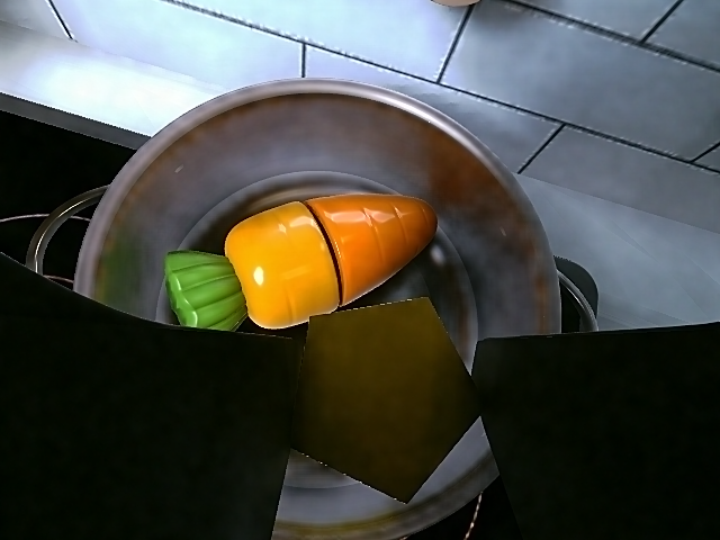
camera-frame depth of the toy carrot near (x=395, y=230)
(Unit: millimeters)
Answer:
around 142 millimeters
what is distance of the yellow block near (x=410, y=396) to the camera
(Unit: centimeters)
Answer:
around 9.0 centimeters
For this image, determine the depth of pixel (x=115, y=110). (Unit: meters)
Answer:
around 0.182 meters
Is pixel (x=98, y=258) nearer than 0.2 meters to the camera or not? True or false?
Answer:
true
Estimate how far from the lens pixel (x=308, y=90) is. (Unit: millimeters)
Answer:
around 131 millimeters
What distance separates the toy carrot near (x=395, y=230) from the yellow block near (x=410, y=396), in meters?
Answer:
around 0.064 meters
